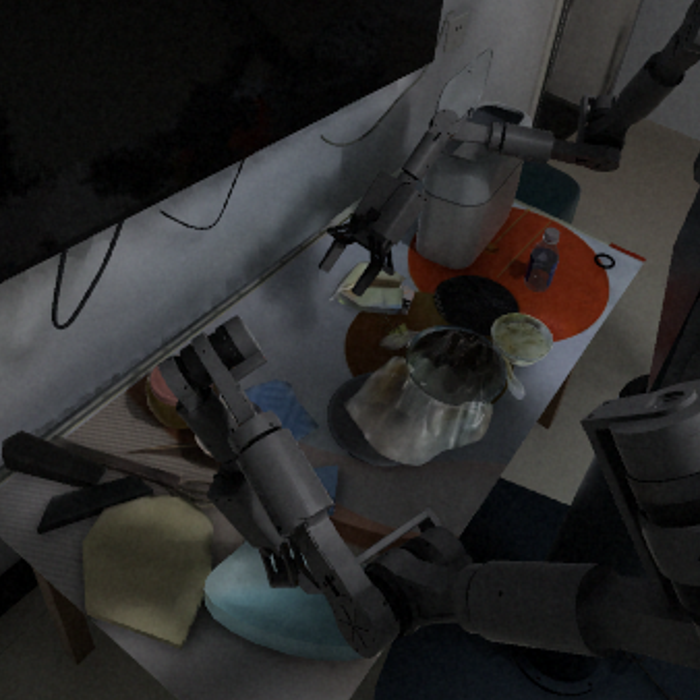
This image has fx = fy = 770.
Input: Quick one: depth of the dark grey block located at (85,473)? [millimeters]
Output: About 1199 millimeters from the camera.
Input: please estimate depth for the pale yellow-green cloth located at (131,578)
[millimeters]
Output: It's 1109 millimeters away.
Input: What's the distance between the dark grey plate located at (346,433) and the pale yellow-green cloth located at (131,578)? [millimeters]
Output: About 375 millimeters apart.
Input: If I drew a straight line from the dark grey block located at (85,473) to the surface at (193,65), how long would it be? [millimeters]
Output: About 607 millimeters.
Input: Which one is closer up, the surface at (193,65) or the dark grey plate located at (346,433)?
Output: The surface at (193,65), it seems.
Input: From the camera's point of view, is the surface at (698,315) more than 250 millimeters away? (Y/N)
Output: Y
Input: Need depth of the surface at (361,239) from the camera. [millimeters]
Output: Maybe 1277 millimeters.
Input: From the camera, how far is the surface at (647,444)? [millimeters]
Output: Depth: 429 millimeters.
